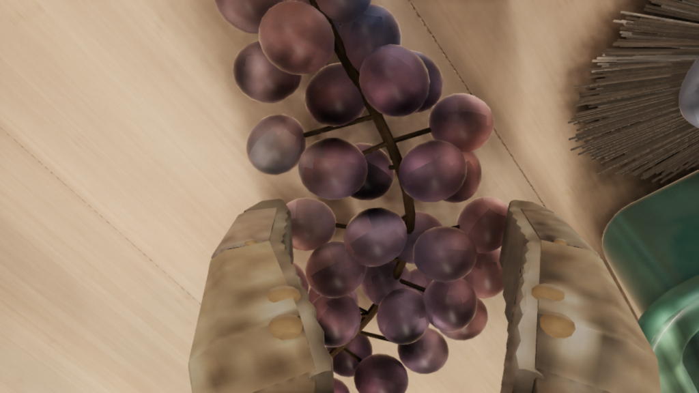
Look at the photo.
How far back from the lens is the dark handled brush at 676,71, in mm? I'd estimate 179 millimetres.
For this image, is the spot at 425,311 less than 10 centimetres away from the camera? No.
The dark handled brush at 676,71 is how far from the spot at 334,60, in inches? Looks like 4.4 inches.
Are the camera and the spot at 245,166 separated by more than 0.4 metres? No.
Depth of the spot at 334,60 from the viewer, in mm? 206 millimetres or so.
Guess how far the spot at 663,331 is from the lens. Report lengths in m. The camera is 0.173 metres from the spot at 663,331.
